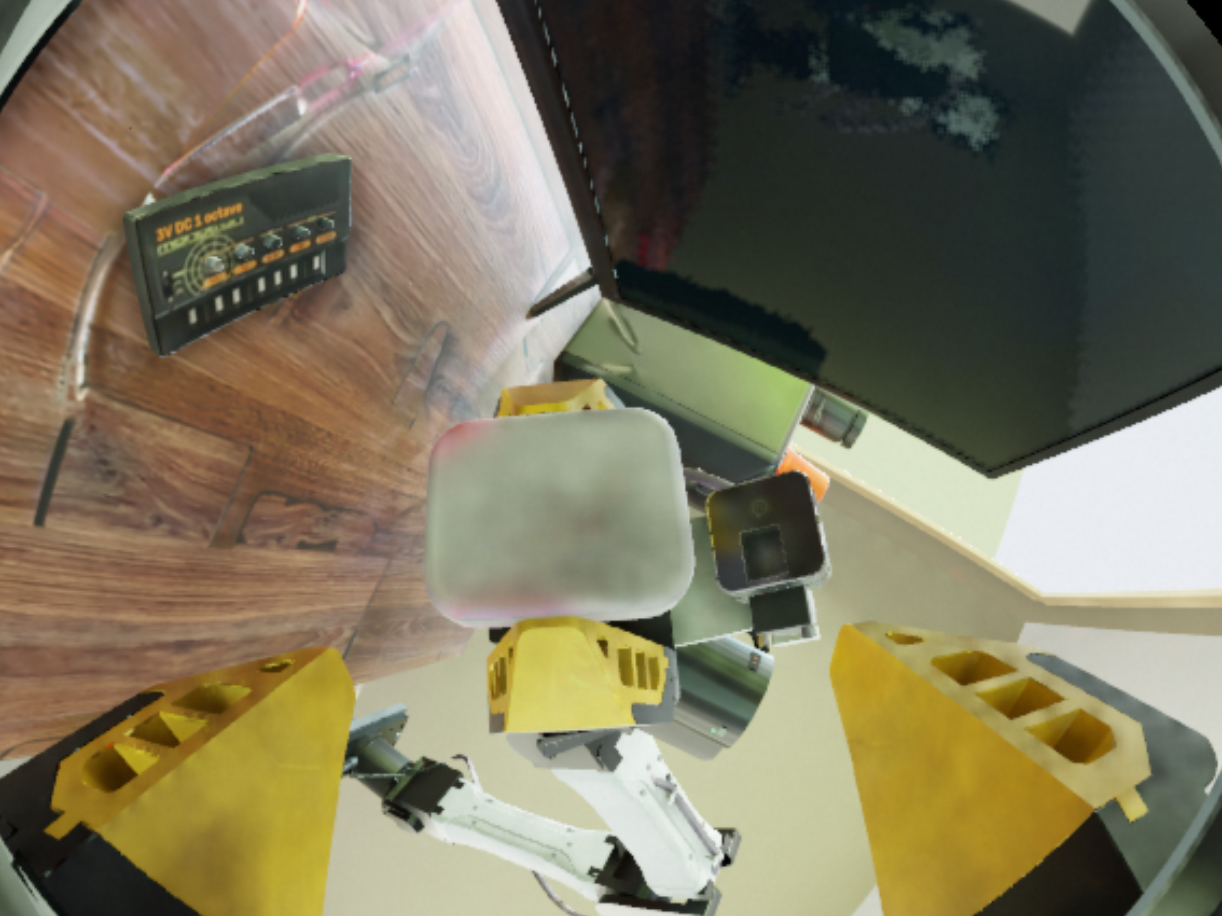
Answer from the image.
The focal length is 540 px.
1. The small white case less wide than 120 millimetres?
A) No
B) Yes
B) Yes
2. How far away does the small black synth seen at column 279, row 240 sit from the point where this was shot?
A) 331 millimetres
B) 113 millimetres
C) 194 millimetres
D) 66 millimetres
C) 194 millimetres
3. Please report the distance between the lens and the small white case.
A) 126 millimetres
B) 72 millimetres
A) 126 millimetres
